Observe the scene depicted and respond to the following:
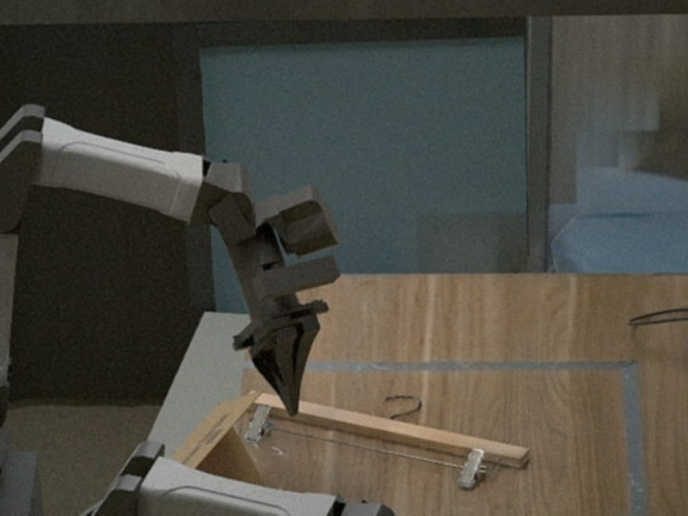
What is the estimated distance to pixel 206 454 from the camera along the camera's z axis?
3817 mm

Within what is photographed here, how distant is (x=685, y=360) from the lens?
4.379 meters

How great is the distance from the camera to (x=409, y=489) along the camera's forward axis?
415.1cm

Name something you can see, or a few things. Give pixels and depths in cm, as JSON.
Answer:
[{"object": "wooden hanger", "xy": [398, 430], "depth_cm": 423.6}]

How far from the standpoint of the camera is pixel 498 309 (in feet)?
14.769

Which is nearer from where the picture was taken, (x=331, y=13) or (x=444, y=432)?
(x=331, y=13)

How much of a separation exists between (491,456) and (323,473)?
19.3 centimetres

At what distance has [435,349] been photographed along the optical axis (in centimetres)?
442.3

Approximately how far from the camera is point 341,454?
4.221 meters

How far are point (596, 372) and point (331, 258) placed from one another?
51.0cm

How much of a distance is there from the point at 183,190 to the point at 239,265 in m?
0.113

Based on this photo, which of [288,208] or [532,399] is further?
[532,399]

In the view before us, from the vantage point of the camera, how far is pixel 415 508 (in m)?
4.116

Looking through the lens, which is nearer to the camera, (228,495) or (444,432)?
(228,495)

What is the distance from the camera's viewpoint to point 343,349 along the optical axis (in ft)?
14.539

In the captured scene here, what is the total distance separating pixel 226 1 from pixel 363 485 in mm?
1462

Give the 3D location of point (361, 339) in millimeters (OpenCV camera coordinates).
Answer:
(21, 99, 4450)

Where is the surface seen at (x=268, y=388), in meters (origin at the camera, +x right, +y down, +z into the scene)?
(-0.090, 0.155, 4.357)
